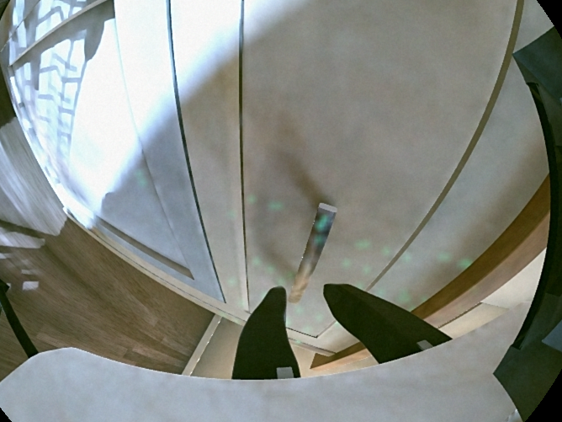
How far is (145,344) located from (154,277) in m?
1.220

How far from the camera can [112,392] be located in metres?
0.031

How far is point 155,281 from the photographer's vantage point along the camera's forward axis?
119.3cm

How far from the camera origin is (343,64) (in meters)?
0.082

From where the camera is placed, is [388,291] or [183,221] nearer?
[388,291]

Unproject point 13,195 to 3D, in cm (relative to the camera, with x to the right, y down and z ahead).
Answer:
(-74.4, -3.3, 32.8)

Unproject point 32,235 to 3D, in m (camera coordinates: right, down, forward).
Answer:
(-0.767, 0.086, 0.417)

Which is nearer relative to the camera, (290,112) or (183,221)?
(290,112)

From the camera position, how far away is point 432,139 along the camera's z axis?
0.089 metres

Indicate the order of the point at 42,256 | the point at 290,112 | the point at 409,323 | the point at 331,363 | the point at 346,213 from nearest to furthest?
the point at 409,323, the point at 290,112, the point at 346,213, the point at 331,363, the point at 42,256

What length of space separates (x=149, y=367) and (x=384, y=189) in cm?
198.6

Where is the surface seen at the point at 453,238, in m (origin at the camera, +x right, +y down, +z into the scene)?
(0.111, 0.019, 0.120)

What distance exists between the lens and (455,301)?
0.441ft

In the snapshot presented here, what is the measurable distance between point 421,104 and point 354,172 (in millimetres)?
50

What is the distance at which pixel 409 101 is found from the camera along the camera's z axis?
0.270ft

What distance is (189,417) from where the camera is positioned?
0.104 ft

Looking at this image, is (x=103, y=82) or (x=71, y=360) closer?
(x=71, y=360)

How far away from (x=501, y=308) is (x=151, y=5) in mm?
2099

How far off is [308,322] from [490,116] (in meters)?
0.306

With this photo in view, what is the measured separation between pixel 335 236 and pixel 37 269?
2.978ft

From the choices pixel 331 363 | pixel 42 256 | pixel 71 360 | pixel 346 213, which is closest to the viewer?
pixel 71 360

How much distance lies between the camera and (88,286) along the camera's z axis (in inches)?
27.47

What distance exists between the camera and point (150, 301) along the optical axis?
1181 millimetres
